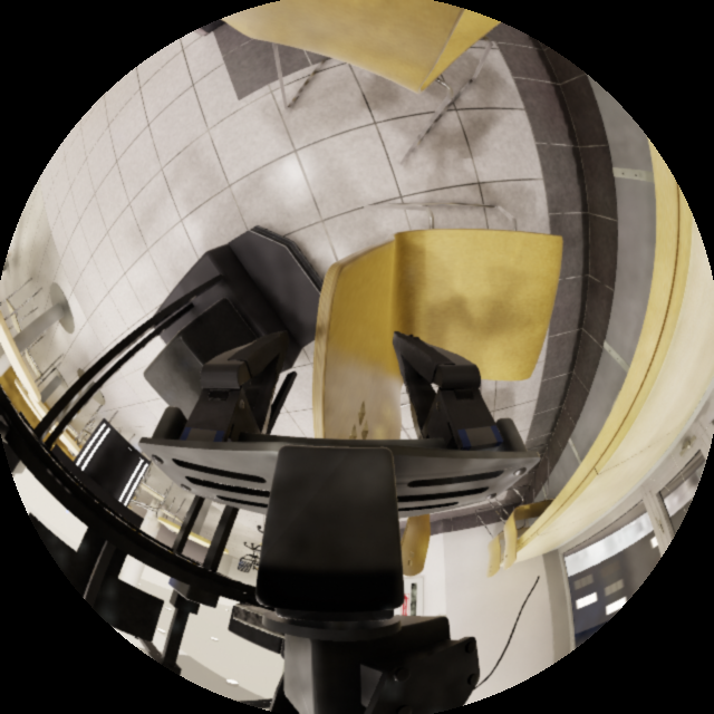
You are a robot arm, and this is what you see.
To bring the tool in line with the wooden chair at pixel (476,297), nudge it right.
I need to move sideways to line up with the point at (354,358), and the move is 1.1cm to the right.
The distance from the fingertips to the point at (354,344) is 5.9cm.
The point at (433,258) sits 39.9cm from the gripper's fingertips.
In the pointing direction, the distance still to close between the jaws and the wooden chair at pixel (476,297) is 32.6cm.
